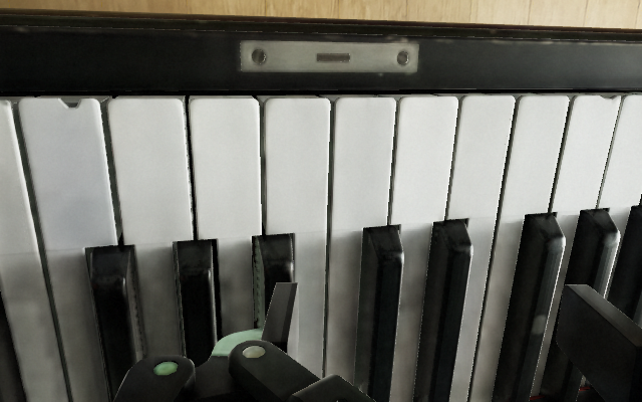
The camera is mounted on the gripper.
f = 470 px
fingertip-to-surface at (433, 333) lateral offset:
right: 1 cm
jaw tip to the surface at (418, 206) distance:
3 cm
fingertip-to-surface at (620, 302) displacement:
right: 10 cm, down: 3 cm, forward: 5 cm
